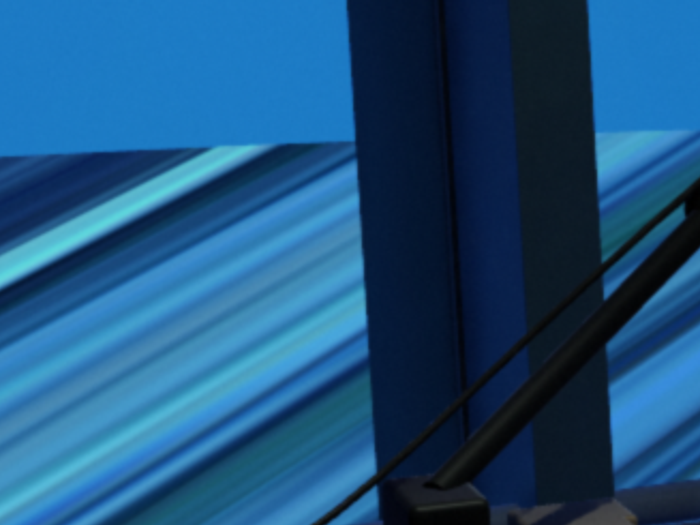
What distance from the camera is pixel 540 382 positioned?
4.449m

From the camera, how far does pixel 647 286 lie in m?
4.534

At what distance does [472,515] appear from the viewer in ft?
14.242

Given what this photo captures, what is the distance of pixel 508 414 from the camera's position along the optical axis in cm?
442.3

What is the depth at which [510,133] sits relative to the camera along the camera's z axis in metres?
4.956

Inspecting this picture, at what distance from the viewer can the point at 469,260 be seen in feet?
16.754

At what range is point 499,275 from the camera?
16.504ft

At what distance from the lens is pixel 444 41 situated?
5096mm
